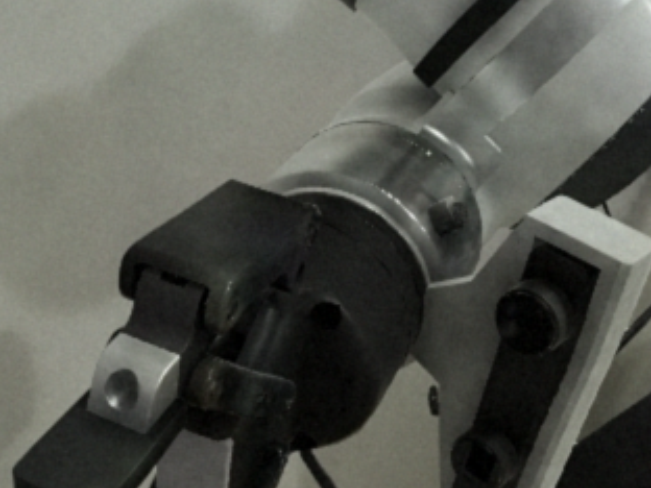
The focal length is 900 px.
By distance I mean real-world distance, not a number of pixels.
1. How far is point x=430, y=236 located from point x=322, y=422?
~7.4 centimetres
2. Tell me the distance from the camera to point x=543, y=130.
I'd say 33.3 centimetres.
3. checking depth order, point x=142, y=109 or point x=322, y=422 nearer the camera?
Should be point x=322, y=422.
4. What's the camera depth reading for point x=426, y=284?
Somewhere near 31.3 centimetres.
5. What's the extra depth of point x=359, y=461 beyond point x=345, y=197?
Approximately 86.3 centimetres.
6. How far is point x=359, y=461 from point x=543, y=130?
They're about 90.3 centimetres apart.
